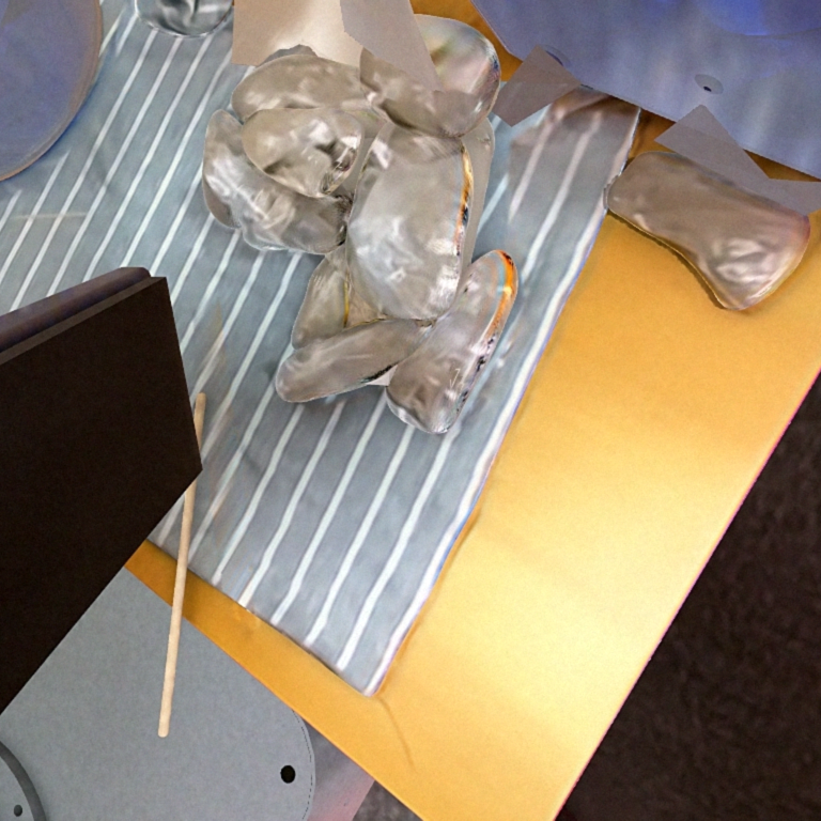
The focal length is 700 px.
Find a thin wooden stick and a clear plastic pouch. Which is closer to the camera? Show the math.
Thin wooden stick: at (189, 508), depth: about 35.3 cm
Clear plastic pouch: at (729, 191), depth: about 29.7 cm
Depths: 29.7 < 35.3
Closer: clear plastic pouch
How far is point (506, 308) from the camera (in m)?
0.313
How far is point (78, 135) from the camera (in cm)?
41.5
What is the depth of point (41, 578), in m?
0.066
